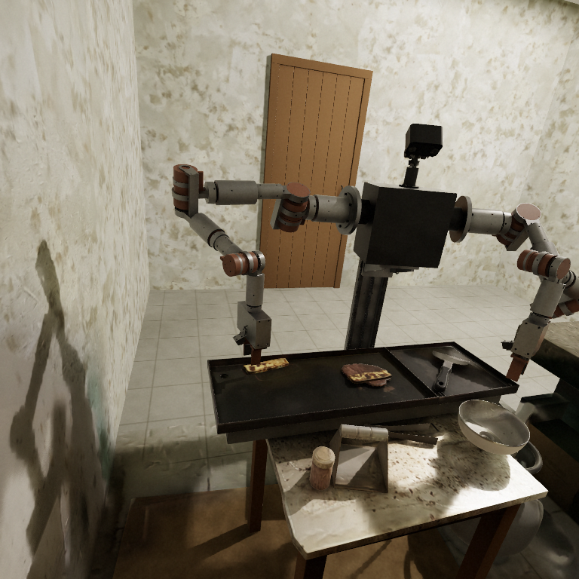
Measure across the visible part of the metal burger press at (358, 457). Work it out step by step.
Real size ~ 13.6 cm
Edge pixels: (358, 426), (358, 490)
Size in the image = 490 - 426 = 64 px
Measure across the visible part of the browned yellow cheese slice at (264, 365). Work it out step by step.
Real size ~ 13.4 cm
Edge pixels: (245, 370), (287, 361)
Size in the image = sqrt((287 - 245)**2 + (370 - 361)**2) = 43 px
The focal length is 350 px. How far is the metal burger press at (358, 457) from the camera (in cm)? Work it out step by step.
Depth = focal length * real size / size in the image = 350 * 13.6 / 64 = 74.4 cm
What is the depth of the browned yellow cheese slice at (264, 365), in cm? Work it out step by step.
Depth = focal length * real size / size in the image = 350 * 13.4 / 43 = 109.1 cm
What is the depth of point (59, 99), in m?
1.041
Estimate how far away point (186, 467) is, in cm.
162.6
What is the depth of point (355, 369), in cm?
106.3
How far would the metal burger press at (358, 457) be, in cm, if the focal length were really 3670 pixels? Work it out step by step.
Depth = focal length * real size / size in the image = 3670 * 13.6 / 64 = 779.9 cm
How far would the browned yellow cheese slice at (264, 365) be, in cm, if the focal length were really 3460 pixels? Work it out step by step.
Depth = focal length * real size / size in the image = 3460 * 13.4 / 43 = 1078.2 cm
